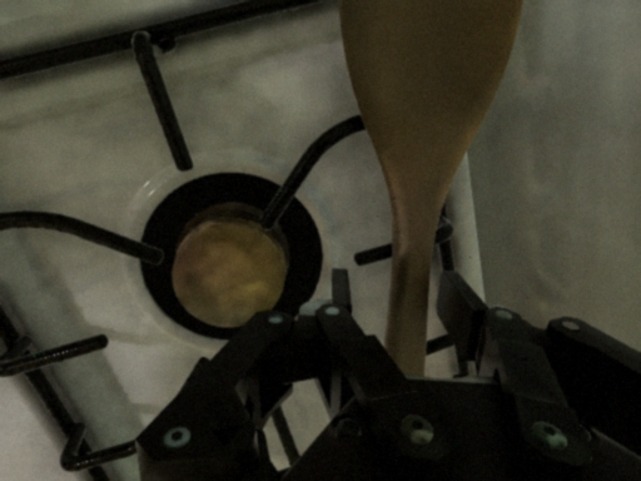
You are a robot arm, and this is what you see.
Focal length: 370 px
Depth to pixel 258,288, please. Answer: The distance from the camera to pixel 258,288 is 20.0 cm.
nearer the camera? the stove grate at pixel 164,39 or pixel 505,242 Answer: Of the stove grate at pixel 164,39 and pixel 505,242, the one in front from the camera's view is the stove grate at pixel 164,39.
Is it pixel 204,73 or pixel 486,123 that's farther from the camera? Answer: Between pixel 204,73 and pixel 486,123, the greater distance from the camera belongs to pixel 486,123.
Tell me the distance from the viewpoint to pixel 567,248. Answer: Relative to the camera, pixel 567,248 sits at a depth of 21.3 cm.
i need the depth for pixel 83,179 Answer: The scene depth at pixel 83,179 is 18.5 cm.
